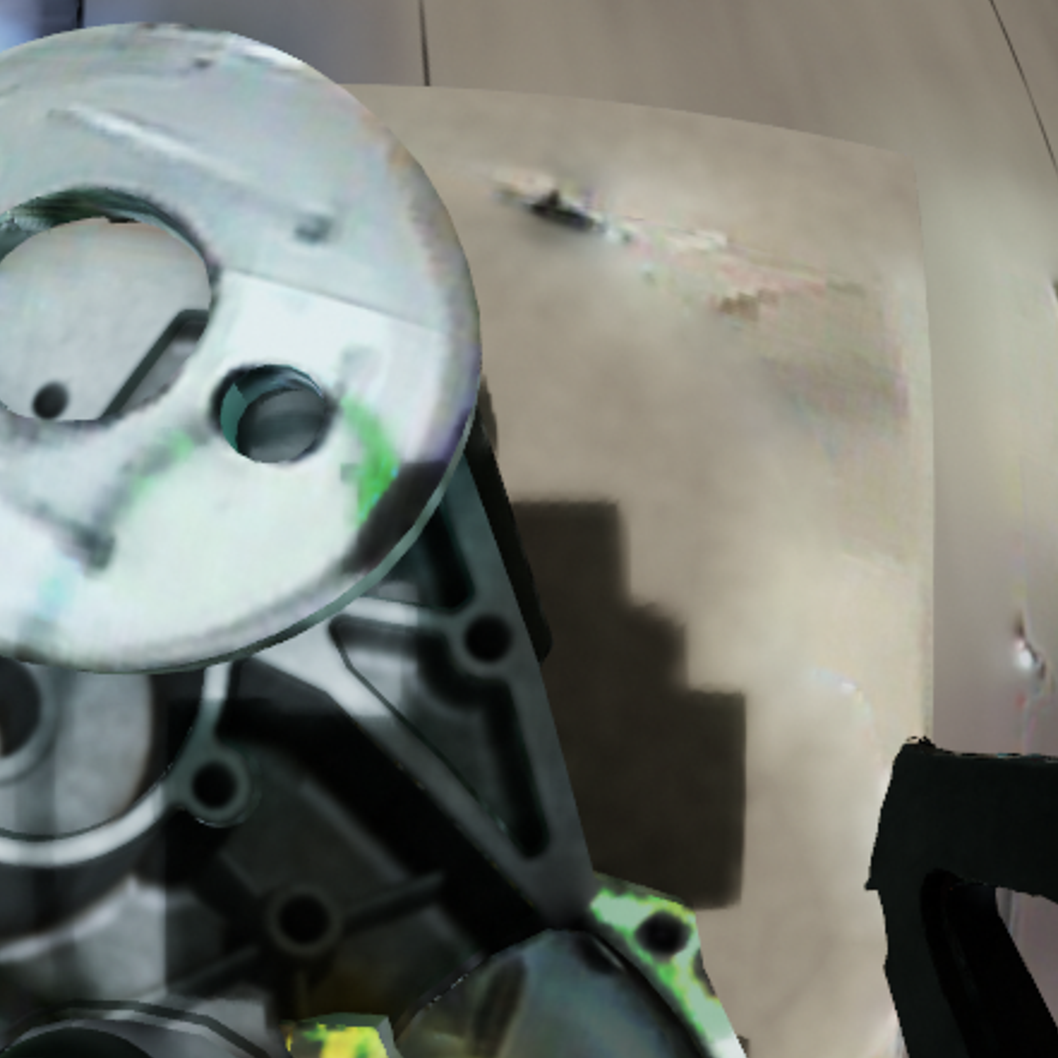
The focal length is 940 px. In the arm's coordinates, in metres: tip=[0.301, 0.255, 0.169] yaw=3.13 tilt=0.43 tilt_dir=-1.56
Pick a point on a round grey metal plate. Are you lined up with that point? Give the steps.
Round grey metal plate: pixel (137, 557)
Going straight down, the gripper lands at: (430, 761)
Gap right in the picture ≈ -0.062 m
Gap up in the picture ≈ 0.043 m
Picture right, in the arm's axes = (cos(yaw), sin(yaw)) = (cos(3.13), sin(3.13)) = (-1.000, 0.012)
Picture up, in the arm's axes = (-sin(yaw), cos(yaw)) = (-0.012, -1.000)
Move = gap right · picture right + gap up · picture up = -0.062 · (-1.000, 0.012) + 0.043 · (-0.012, -1.000) = (0.061, -0.044) m
Goal = tip + move = (0.301, 0.255) + (0.061, -0.044) = (0.362, 0.211) m
Length of the move = √(0.061² + (-0.044)²) = 0.075 m
Lined up (within 0.02 m)? 0.075 ≥ 0.02, so no
